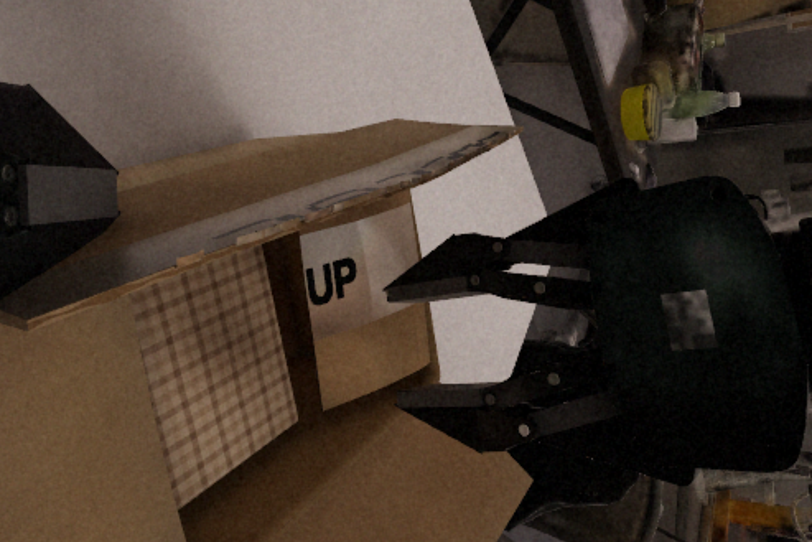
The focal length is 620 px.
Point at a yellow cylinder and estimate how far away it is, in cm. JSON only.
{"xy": [638, 106], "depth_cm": 120.5}
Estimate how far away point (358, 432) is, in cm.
29.2
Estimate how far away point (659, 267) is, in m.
0.183
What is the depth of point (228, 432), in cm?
26.3
